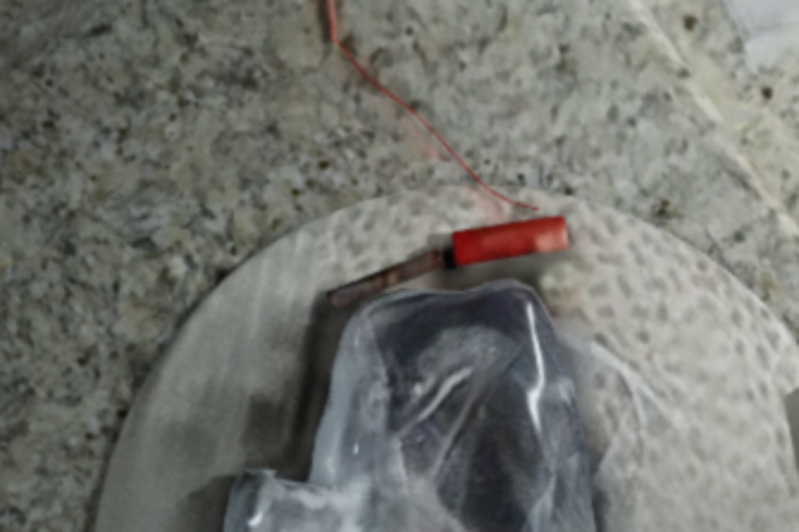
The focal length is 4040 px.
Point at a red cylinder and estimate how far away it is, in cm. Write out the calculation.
Pixel: (530, 234)
Endpoints: (453, 248), (567, 231)
Size in the image = sqrt((567 - 453)^2 + (248 - 231)^2) = 115 px
Real size ≈ 6.3 cm
Depth = focal length * real size / size in the image = 4040 * 6.3 / 115 = 221.3 cm
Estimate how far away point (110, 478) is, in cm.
220.2
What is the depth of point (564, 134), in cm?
221.4
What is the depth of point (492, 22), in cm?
221.2
